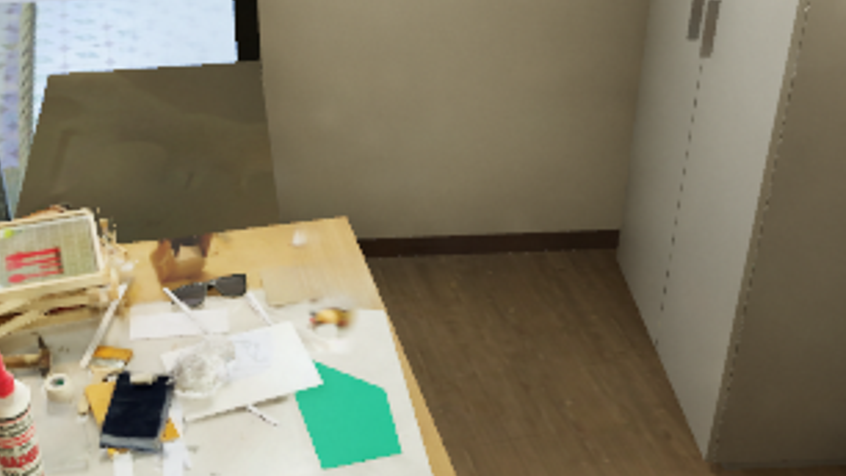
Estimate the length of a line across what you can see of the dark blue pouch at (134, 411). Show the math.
Physical span ≈ 9.7 cm
Endpoints: (108, 406), (168, 418)
Span in the image = √((168 - 108)² + (418 - 406)²) = 61 px
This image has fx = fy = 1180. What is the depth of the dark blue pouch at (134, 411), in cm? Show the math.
Depth = focal length · physical span / span in the image = 1180 · 9.7 / 61 = 187.6 cm
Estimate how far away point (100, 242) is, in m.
2.050
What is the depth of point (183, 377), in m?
1.861
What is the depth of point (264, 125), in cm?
276.1
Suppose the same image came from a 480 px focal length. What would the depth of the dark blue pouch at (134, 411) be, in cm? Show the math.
Depth = focal length · physical span / span in the image = 480 · 9.7 / 61 = 76.3 cm
